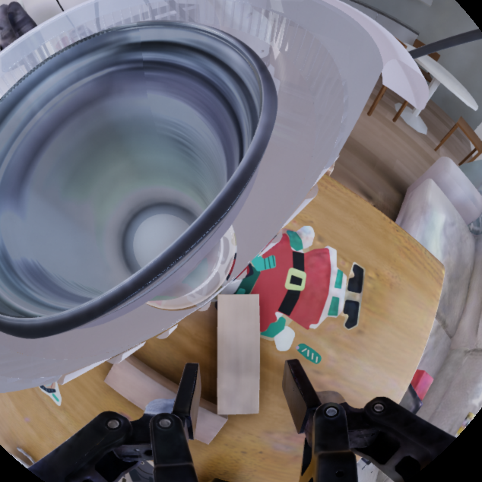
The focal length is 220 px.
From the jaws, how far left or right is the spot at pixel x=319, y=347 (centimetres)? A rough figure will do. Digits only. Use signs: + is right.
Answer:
+5
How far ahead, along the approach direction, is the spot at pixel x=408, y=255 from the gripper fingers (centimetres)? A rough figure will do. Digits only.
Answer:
5
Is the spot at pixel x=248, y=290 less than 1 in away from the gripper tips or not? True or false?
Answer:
False.
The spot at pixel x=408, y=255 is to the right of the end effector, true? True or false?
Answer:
True.
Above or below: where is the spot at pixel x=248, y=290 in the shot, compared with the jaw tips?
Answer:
Above.
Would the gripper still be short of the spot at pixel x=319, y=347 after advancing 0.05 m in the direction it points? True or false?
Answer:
False.
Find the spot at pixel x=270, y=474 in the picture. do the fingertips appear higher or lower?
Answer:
Higher.
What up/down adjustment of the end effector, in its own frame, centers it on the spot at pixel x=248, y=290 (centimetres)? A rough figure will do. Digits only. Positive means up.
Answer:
+4
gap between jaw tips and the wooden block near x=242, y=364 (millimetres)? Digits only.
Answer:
7
